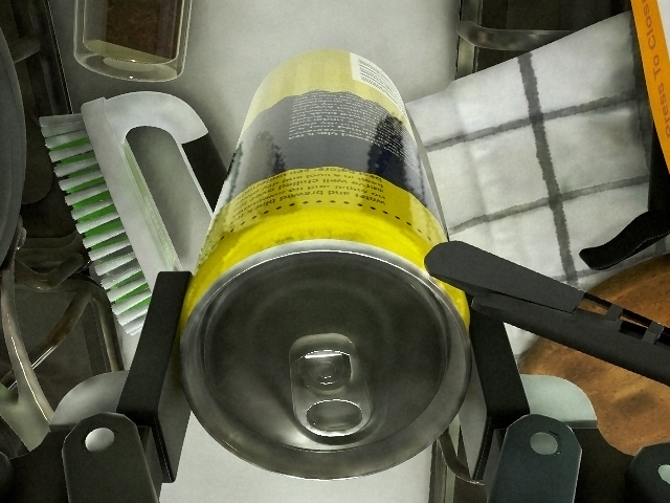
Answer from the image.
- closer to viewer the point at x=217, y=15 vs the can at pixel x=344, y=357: The can at pixel x=344, y=357
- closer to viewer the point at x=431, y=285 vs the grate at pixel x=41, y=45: The point at x=431, y=285
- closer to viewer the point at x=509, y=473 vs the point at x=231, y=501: The point at x=509, y=473
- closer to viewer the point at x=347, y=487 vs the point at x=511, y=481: The point at x=511, y=481
